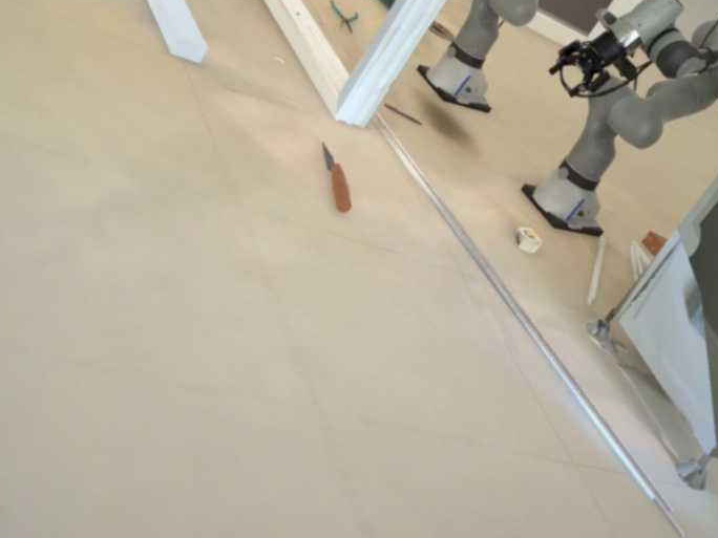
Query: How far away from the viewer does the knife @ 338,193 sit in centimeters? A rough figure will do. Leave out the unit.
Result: 282
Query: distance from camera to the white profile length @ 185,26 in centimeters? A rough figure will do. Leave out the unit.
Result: 308
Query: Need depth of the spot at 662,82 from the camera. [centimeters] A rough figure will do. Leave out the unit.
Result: 339
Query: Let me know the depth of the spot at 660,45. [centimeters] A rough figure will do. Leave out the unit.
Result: 307
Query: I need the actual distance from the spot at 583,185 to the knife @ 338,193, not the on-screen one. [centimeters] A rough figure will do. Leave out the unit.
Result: 89
